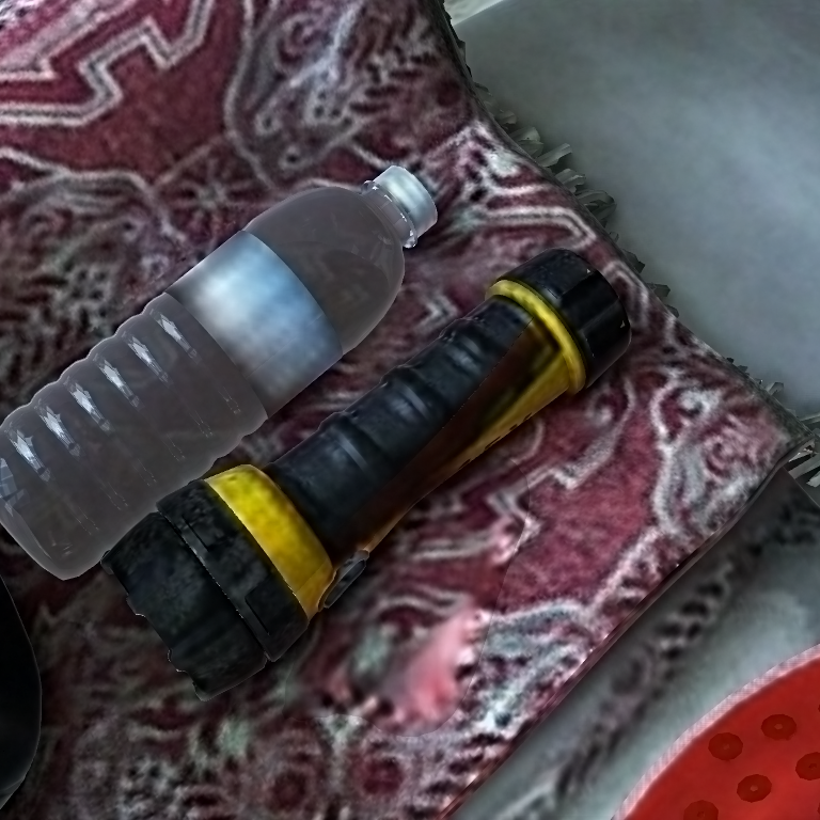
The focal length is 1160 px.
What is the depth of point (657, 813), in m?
0.169
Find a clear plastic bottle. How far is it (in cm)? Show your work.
Position in the image: (32, 482)
Edges: (147, 303), (254, 431)
Size in pixels = √((254 − 147)² + (431 − 303)²) = 167 px
Real size ≈ 6.0 cm
Distance = focal length × real size / size in pixels = 1160 × 6.0 / 167 = 41.7 cm
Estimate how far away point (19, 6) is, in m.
0.432
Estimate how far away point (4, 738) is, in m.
0.359
